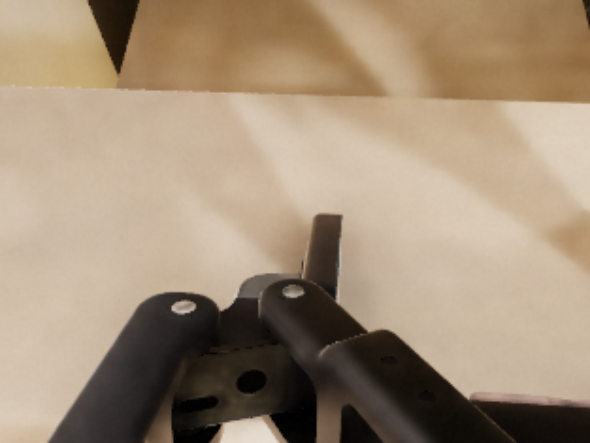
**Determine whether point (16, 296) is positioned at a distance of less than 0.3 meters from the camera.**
Yes.

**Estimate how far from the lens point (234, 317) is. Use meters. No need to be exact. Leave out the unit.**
0.12

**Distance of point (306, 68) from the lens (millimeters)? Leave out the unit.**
539

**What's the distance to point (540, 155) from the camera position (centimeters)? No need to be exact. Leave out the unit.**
18

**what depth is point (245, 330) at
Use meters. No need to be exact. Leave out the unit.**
0.12

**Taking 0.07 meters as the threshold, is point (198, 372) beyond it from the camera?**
Yes.

